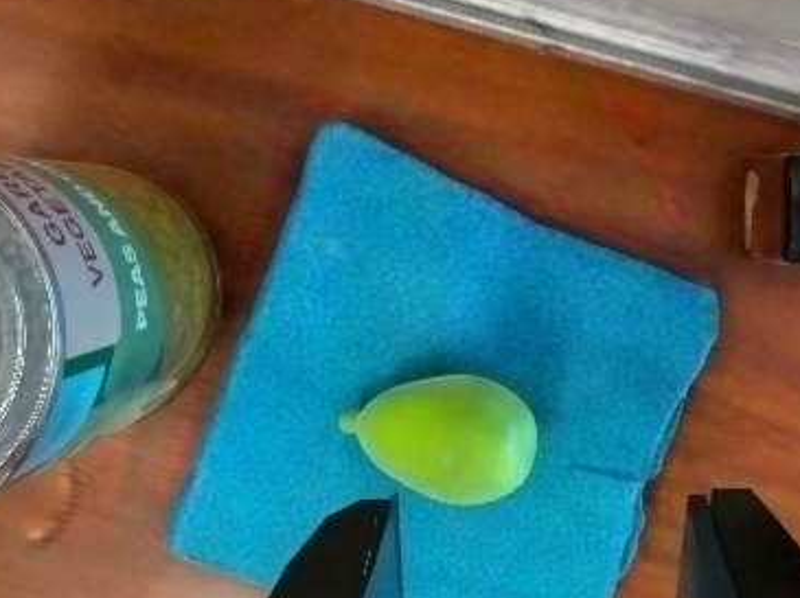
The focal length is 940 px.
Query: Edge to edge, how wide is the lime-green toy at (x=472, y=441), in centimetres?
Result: 2.6cm
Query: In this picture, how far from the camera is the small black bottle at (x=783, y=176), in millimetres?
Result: 193mm
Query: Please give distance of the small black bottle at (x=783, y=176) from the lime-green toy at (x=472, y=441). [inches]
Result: 3.3in
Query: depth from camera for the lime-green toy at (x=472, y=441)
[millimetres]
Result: 194mm
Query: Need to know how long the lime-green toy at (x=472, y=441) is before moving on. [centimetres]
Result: 3.9cm
